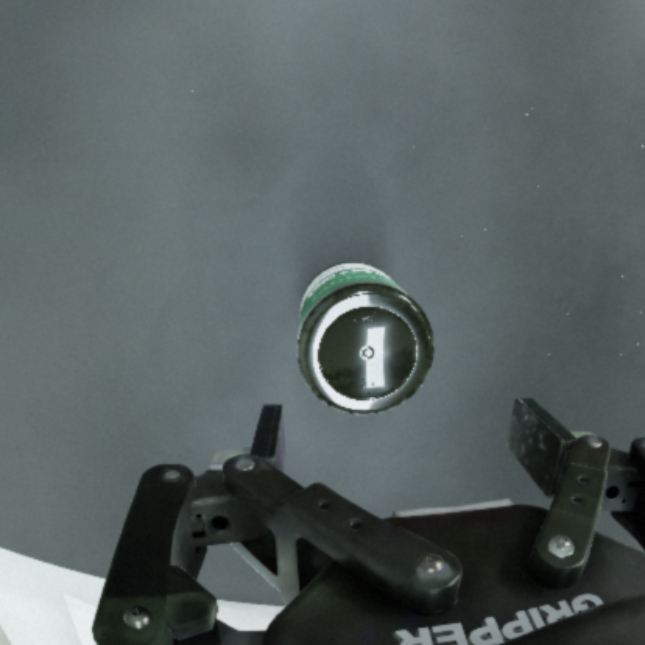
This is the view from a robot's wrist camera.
For the tool to point directly at the green bottle located at [359, 352], does it move up or down in the camera picture? Tell me briefly. -> Up, in its own frame.
How far forward until the jaws are level with the green bottle located at [359, 352] (cm)? Tell me briefly. -> 3.7 cm in the pointing direction.
lateral offset of the green bottle located at [359, 352] from the gripper fingers (cm)? Answer in a sentence. -> My estimate is 1.0 cm left.
In the left-right direction, how far is point [636, 136] from the fingers (cm)? Tell me briefly. -> Roughly 23.7 cm right.
Which way and how far, horizontally and vertically, to line the fingers up with point [144, 262] (cm)? Tell me briefly. -> 15.1 cm left and 4.1 cm up, then it's aligned.
Quick one: depth of point [144, 262] (cm)? Answer in a sentence. -> The camera is 30.0 cm from point [144, 262].
Determine, in the wrist camera frame, whether the TCP must shift up or down to point straight at point [393, 326]. Answer in a sentence. -> I'd say up.
